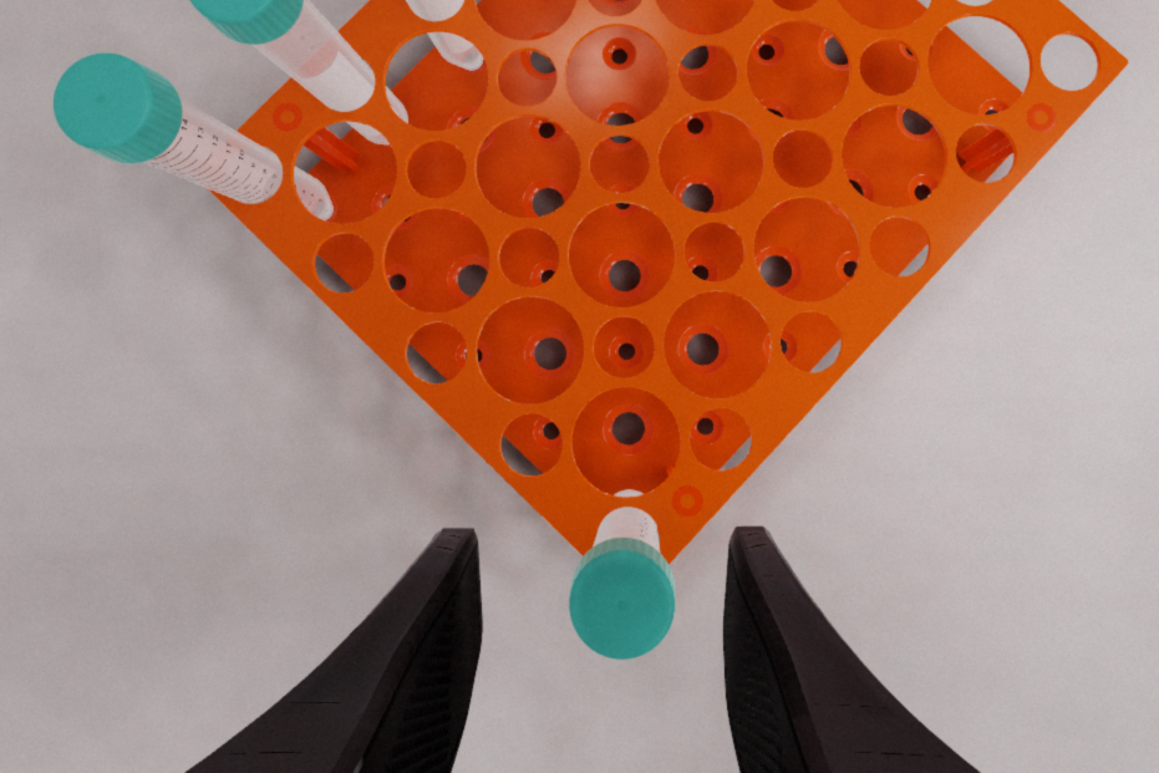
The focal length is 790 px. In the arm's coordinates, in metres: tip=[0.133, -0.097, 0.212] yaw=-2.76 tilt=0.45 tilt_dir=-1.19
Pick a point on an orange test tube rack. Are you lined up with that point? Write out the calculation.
Orange test tube rack: at (755, 151)
Spot straight below the gripper: (621, 469)
Error right in the image ≈ 0.046 m
Error up in the image ≈ 0.107 m
Image right, in the arm's axes = (cos(yaw), sin(yaw)) = (cos(-2.76), sin(-2.76)) = (-0.928, -0.372)
Image up, in the arm's axes = (-sin(yaw), cos(yaw)) = (0.372, -0.928)
Move = error right × image right + error up × image up = 0.046 × (-0.928, -0.372) + 0.107 × (0.372, -0.928) = (-0.003, -0.116) m
Target = tip + move = (0.133, -0.097) + (-0.003, -0.116) = (0.130, -0.213) m
Length of the move = √((-0.003)² + (-0.116)²) = 0.116 m
Lined up (within 0.02 m)? 0.116 ≥ 0.02, so no
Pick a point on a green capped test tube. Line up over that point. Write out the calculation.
Green capped test tube: at (203, 148)
Spot straight below the gripper: (621, 469)
Error right in the image ≈ -0.096 m
Error up in the image ≈ 0.084 m
Image right, in the arm's axes = (cos(yaw), sin(yaw)) = (cos(-2.76), sin(-2.76)) = (-0.928, -0.372)
Image up, in the arm's axes = (-sin(yaw), cos(yaw)) = (0.372, -0.928)
Move = error right × image right + error up × image up = -0.096 × (-0.928, -0.372) + 0.084 × (0.372, -0.928) = (0.120, -0.042) m
Target = tip + move = (0.133, -0.097) + (0.120, -0.042) = (0.253, -0.139) m
Length of the move = √(0.120² + (-0.042)²) = 0.127 m
Lined up already (within 0.02 m)? 0.127 ≥ 0.02, so no
